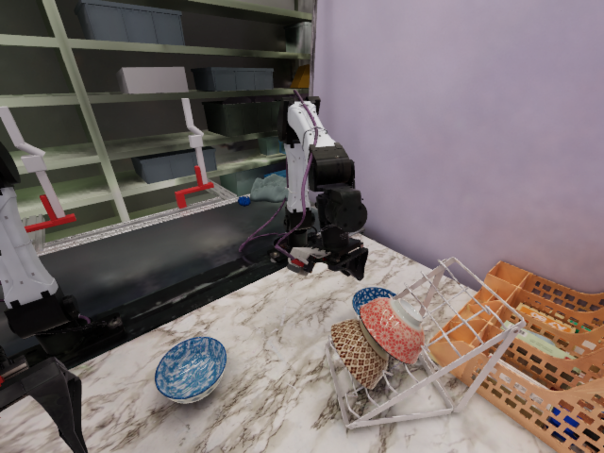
Along the viewing direction, how far away is the patterned bowl at <184, 376>?
(A) 50.7 cm
(B) 27.7 cm
A

Distance from camera to the point at <329, 114>: does it exceed 260 cm?
(A) No
(B) Yes
A

Distance of the orange plastic file organizer at <501, 275> relative to the patterned bowl at <184, 376>?
(A) 77.2 cm
(B) 128.9 cm
(C) 46.3 cm
(D) 215.0 cm
A

Is the camera closer to the white wire dish rack at <515, 328> than to the orange plastic file organizer at <501, 275>?
(A) Yes
(B) No
A

Compute the depth of the point at <328, 117> in camera coordinates.
(A) 104.0 cm
(B) 184.8 cm
(C) 58.5 cm
A

